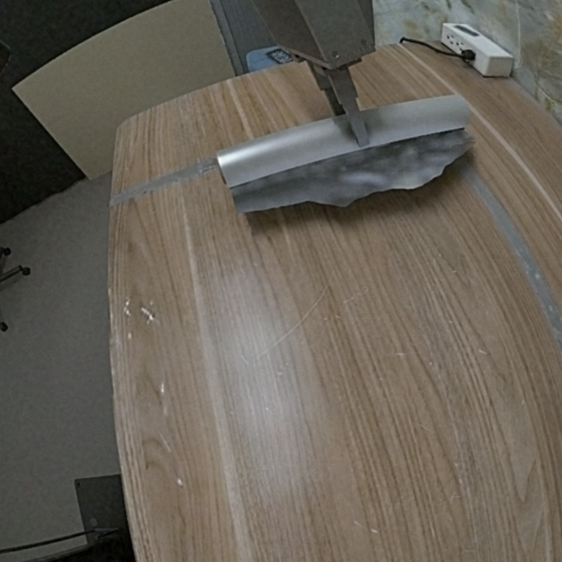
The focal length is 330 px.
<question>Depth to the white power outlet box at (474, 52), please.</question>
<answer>421 mm</answer>
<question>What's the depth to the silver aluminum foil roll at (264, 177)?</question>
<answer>345 mm</answer>
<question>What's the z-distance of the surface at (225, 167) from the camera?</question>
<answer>315 mm</answer>
